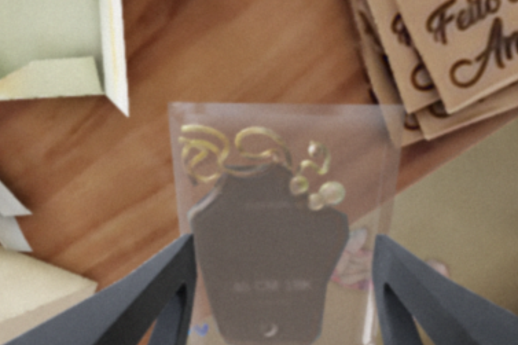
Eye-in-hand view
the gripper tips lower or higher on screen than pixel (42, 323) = higher
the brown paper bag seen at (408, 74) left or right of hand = right
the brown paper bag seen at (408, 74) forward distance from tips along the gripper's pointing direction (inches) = 5
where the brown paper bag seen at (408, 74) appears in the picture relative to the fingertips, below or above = above
